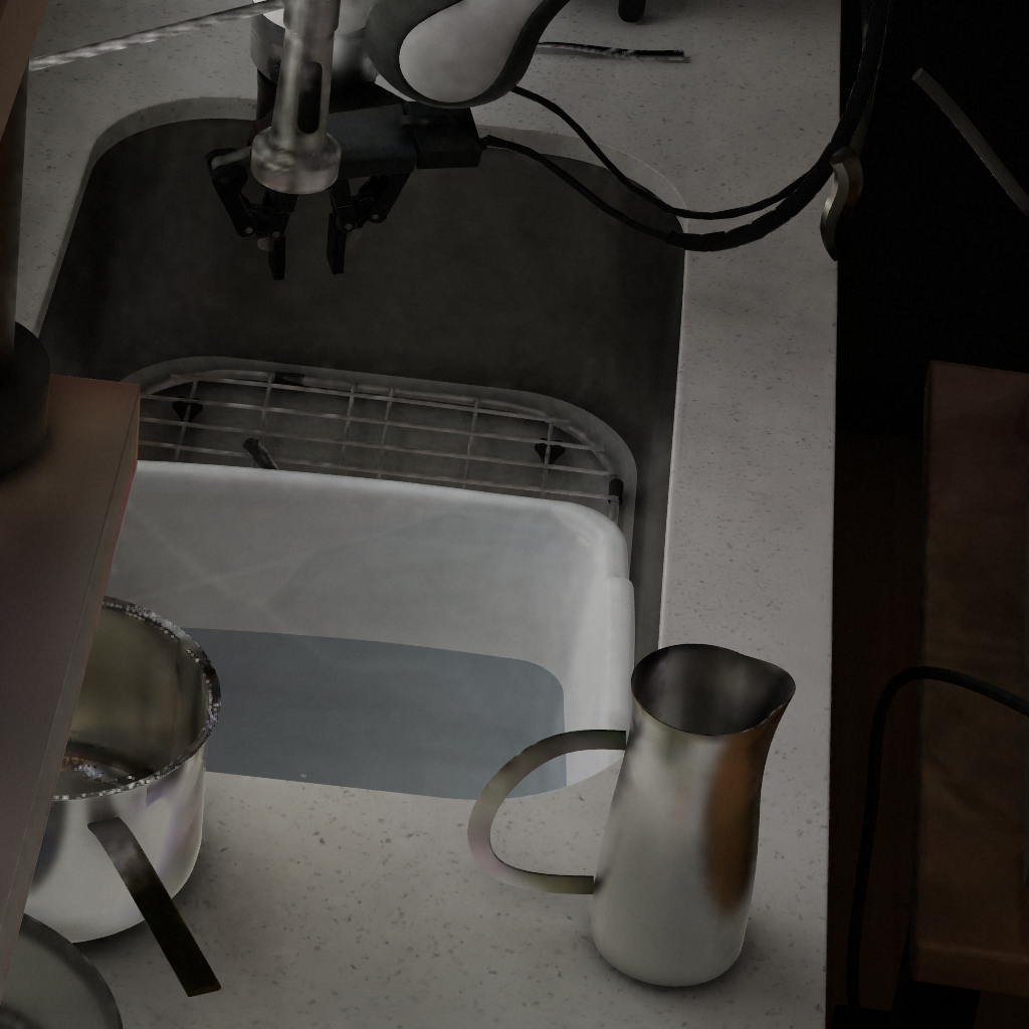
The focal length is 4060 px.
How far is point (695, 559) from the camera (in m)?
2.388
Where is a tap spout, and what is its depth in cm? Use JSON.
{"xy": [292, 165], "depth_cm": 235.3}
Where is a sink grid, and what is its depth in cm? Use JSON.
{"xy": [286, 379], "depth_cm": 287.0}
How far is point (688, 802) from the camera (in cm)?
201.8
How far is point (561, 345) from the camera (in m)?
2.862
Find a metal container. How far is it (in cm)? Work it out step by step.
Pixel: (672, 864)
Opposite edges: (494, 775), (758, 830)
Size in the image = sqrt((758 - 494)^2 + (830 - 775)^2) = 270 px
Actual size: about 13.8 cm
Distance = focal length * actual size / size in the image = 4060 * 13.8 / 270 = 207.5 cm
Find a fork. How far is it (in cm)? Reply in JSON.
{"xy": [665, 56], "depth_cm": 285.8}
